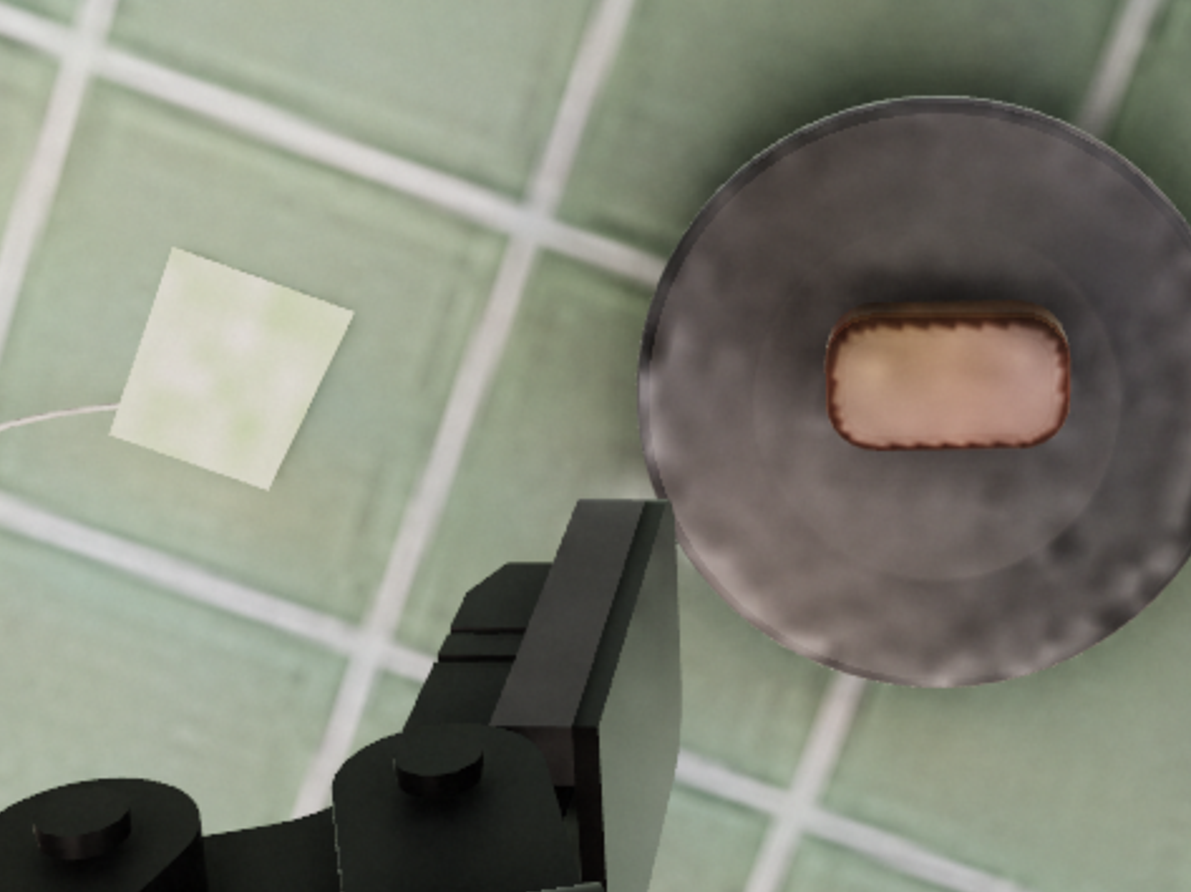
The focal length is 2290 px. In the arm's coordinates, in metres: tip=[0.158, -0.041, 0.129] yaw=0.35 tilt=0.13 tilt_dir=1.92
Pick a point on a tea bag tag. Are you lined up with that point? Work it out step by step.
Tea bag tag: at (240, 419)
Where the gripper would land: (949, 451)
Gap right in the image ≈ -0.073 m
Gap up in the image ≈ 0.000 m
Image right, in the arm's axes = (cos(yaw), sin(yaw)) = (cos(0.35), sin(0.35)) = (0.939, 0.343)
Image up, in the arm's axes = (-sin(yaw), cos(yaw)) = (-0.343, 0.939)
Move = gap right × image right + gap up × image up = -0.073 × (0.939, 0.343) + 0.000 × (-0.343, 0.939) = (-0.069, -0.025) m
Target = tip + move = (0.158, -0.041) + (-0.069, -0.025) = (0.089, -0.066) m
Length of the move = √((-0.069)² + (-0.025)²) = 0.073 m
Lined up (within 0.02 m)? 0.073 ≥ 0.02, so no
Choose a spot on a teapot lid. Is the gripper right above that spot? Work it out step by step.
Teapot lid: at (824, 439)
Where the gripper would land: (949, 451)
Gap right in the image ≈ -0.011 m
Gap up in the image ≈ 0.001 m
Image right, in the arm's axes = (cos(yaw), sin(yaw)) = (cos(0.35), sin(0.35)) = (0.939, 0.343)
Image up, in the arm's axes = (-sin(yaw), cos(yaw)) = (-0.343, 0.939)
Move = gap right × image right + gap up × image up = -0.011 × (0.939, 0.343) + 0.001 × (-0.343, 0.939) = (-0.011, -0.003) m
Target = tip + move = (0.158, -0.041) + (-0.011, -0.003) = (0.147, -0.044) m
Length of the move = √((-0.011)² + (-0.003)²) = 0.011 m
Lined up (within 0.02 m)? 0.011 < 0.02, so yes
